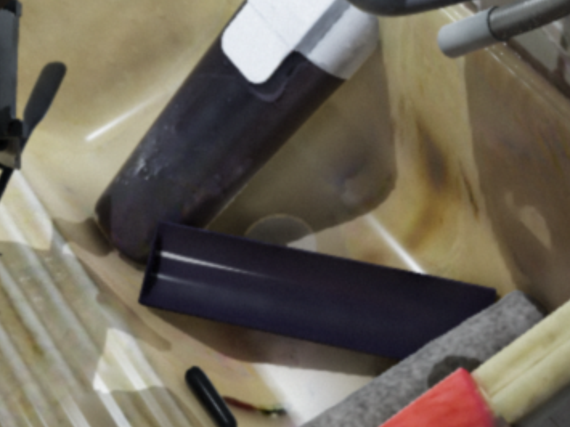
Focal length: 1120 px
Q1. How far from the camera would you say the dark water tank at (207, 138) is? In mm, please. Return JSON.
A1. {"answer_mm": 934}

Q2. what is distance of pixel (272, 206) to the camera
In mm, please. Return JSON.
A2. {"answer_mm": 1050}

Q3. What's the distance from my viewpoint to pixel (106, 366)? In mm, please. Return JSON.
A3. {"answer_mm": 808}

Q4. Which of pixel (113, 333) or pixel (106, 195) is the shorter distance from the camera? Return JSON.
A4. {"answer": "pixel (113, 333)"}

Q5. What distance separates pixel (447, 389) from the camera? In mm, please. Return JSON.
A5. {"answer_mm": 649}

